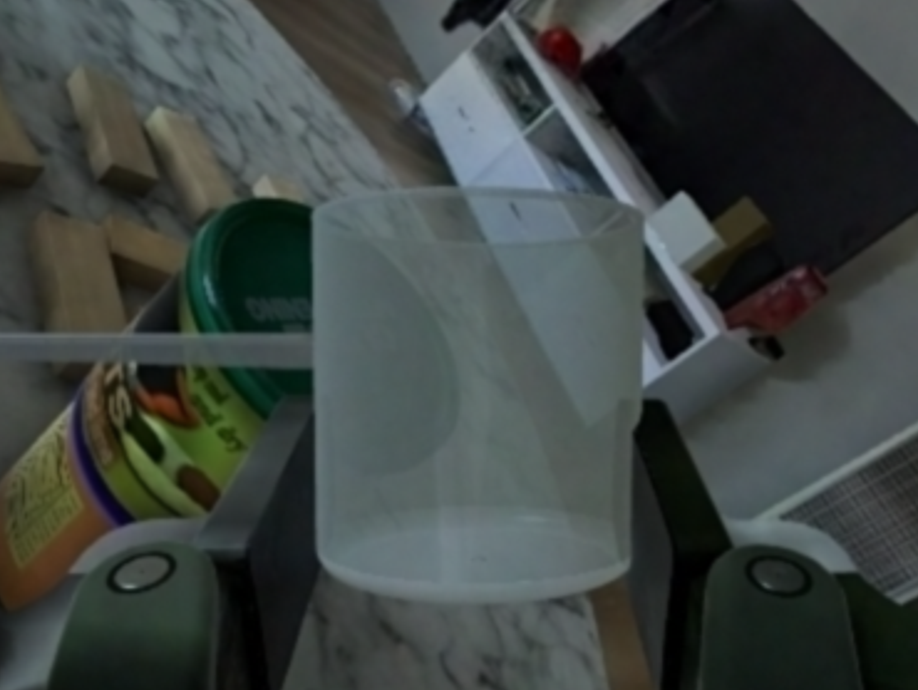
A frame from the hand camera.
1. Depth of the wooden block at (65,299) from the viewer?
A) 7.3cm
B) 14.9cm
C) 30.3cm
C
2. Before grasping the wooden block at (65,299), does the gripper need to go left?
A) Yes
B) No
A
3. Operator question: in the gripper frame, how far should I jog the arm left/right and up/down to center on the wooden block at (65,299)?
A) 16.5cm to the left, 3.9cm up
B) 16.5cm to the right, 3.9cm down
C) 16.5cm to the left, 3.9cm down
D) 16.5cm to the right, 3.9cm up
C
